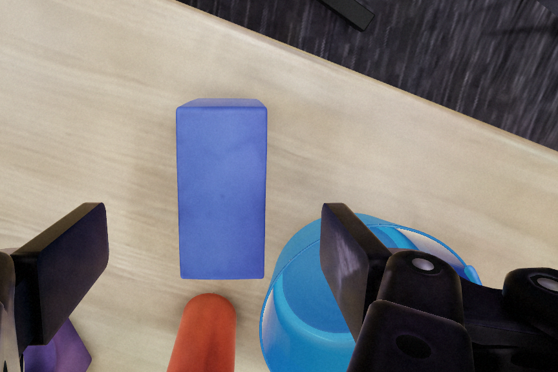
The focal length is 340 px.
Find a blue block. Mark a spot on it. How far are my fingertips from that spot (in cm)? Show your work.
Where the fingertips would meet: pixel (215, 221), depth: about 11.7 cm
Blue block: pixel (223, 160), depth: about 13.5 cm
Forward = object depth - fingertip depth = 13.5 - 11.7 = 1.8 cm
Right of the fingertips: about 0.2 cm
Down from the fingertips: about -2.1 cm
Total distance = sqrt(forward^2 + right^2 + down^2) = sqrt(1.8^2 + 0.2^2 + (-2.1)^2) = 2.8 cm
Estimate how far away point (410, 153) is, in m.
0.213
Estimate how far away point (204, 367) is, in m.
0.170
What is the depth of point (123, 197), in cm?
21.9
